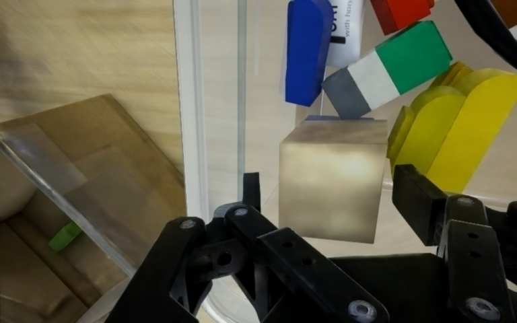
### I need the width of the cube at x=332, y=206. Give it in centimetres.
5.1 cm

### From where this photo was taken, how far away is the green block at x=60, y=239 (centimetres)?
38.9 cm

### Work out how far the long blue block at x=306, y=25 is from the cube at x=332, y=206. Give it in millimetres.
108 mm

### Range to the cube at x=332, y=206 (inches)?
6.7 in

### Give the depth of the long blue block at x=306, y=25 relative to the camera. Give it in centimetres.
19.5 cm

